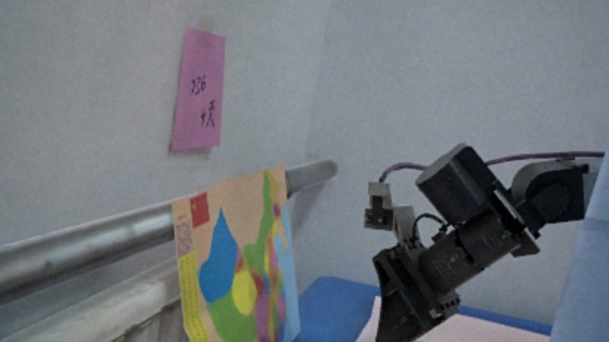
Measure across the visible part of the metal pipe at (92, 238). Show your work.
True size ≈ 4.0 cm
Edge pixels: (86, 222), (103, 267)
Apparent size = √((103 − 86)² + (267 − 222)²) = 48 px
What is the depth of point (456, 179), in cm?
87.9
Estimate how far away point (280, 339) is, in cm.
115.1
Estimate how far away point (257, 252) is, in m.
1.090
